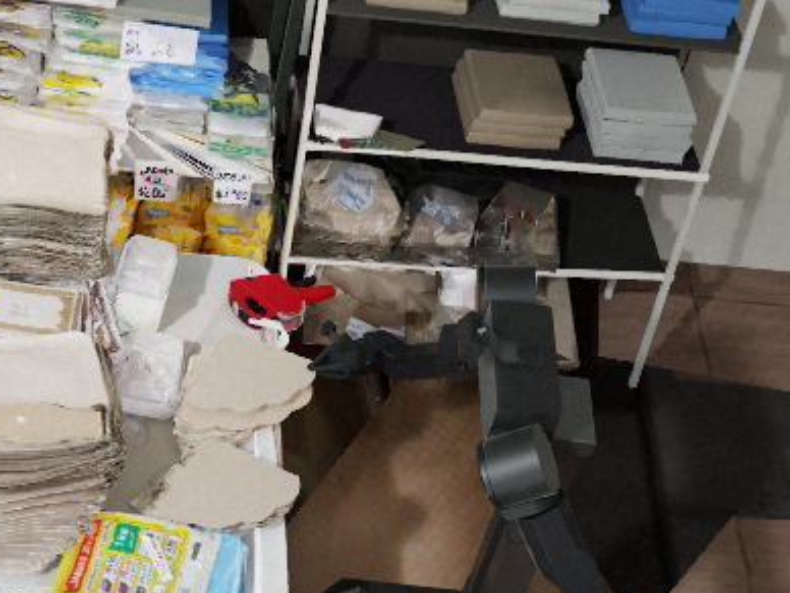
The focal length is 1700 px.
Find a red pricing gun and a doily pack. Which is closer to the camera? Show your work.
Red pricing gun: at (257, 302), depth ≈ 369.9 cm
Doily pack: at (13, 306), depth ≈ 335.2 cm
Comparison: 335.2 < 369.9
Closer to the camera: doily pack
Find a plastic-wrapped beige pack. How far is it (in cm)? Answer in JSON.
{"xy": [357, 217], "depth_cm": 431.2}
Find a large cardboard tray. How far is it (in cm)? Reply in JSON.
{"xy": [21, 375], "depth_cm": 312.0}
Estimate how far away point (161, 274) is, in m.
3.507
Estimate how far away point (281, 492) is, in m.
3.300
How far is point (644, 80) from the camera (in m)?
4.378
